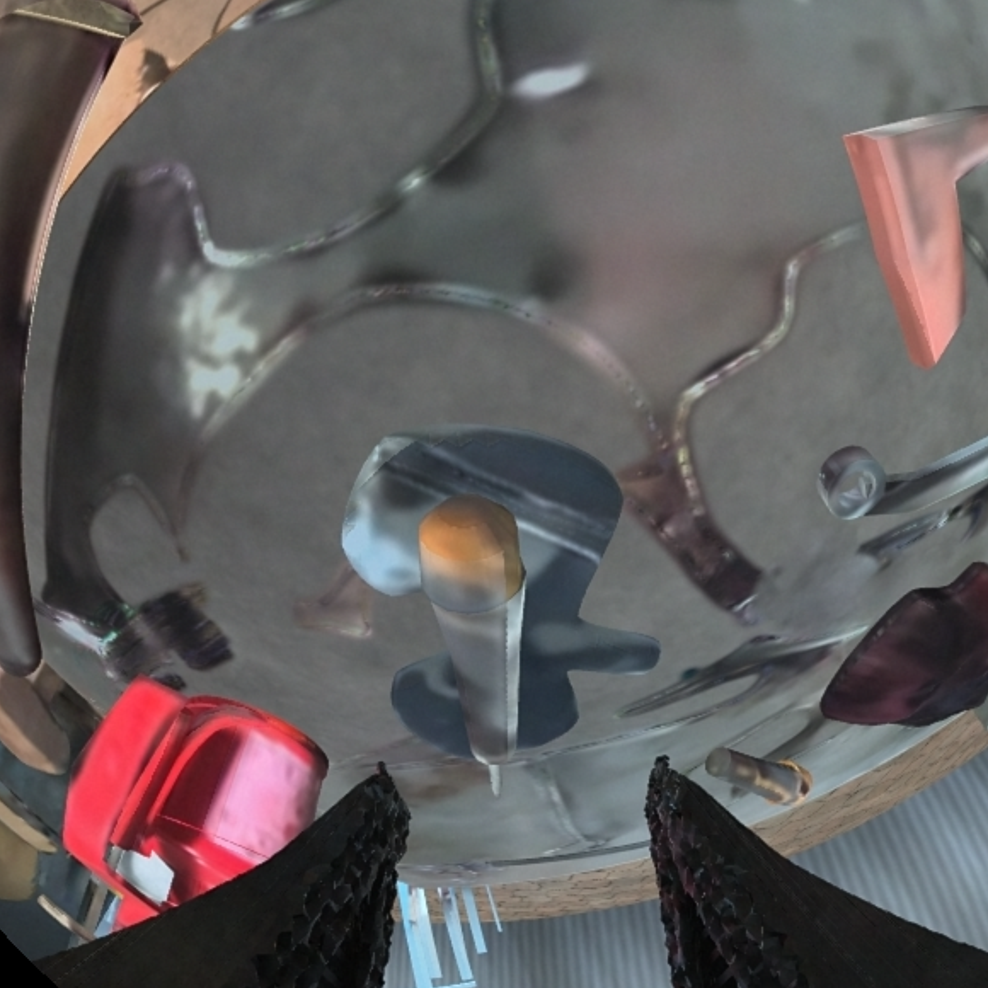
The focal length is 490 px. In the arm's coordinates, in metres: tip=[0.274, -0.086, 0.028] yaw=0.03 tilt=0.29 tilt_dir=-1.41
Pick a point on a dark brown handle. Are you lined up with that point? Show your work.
Dark brown handle: at (0, 307)
Going straight down, the gripper lands at: (519, 599)
Gap right in the picture ≈ -0.137 m
Gap up in the picture ≈ 0.091 m
Picture right, in the arm's axes = (cos(yaw), sin(yaw)) = (cos(0.03), sin(0.03)) = (1.000, 0.030)
Picture up, in the arm's axes = (-sin(yaw), cos(yaw)) = (-0.030, 1.000)
Move = gap right · picture right + gap up · picture up = -0.137 · (1.000, 0.030) + 0.091 · (-0.030, 1.000) = (-0.140, 0.087) m
Target = tip + move = (0.274, -0.086) + (-0.140, 0.087) = (0.134, 0.001) m
Length of the move = √((-0.140)² + 0.087²) = 0.165 m
Lined up (within 0.02 m)? 0.165 ≥ 0.02, so no
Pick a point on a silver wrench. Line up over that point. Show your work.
Silver wrench: at (915, 496)
Going straight down, the gripper lands at: (519, 599)
Gap right in the picture ≈ 0.134 m
Gap up in the picture ≈ 0.016 m
Picture right, in the arm's axes = (cos(yaw), sin(yaw)) = (cos(0.03), sin(0.03)) = (1.000, 0.030)
Picture up, in the arm's axes = (-sin(yaw), cos(yaw)) = (-0.030, 1.000)
Move = gap right · picture right + gap up · picture up = 0.134 · (1.000, 0.030) + 0.016 · (-0.030, 1.000) = (0.134, 0.020) m
Target = tip + move = (0.274, -0.086) + (0.134, 0.020) = (0.408, -0.066) m
Length of the move = √(0.134² + 0.020²) = 0.135 m
Already lined up (within 0.02 m)? 0.135 ≥ 0.02, so no
